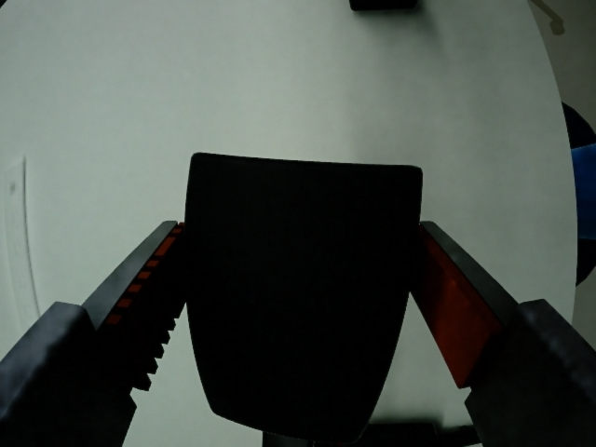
Point (188, 305) further away than point (293, 36)? Return a boolean.
false
Estimate how far from the lens the black seat belt buckle near (334, 281) is. Use m. Leave out the unit.
0.056
Tell me how far into the scene point (13, 116) sits, measured from the camera. Use m. Leave out the unit.
0.294
Depth difference? point (291, 43) vs. point (230, 318). Use m. Leave out the unit.
0.145
point (501, 198) vs point (195, 219), which is further away
point (501, 198)
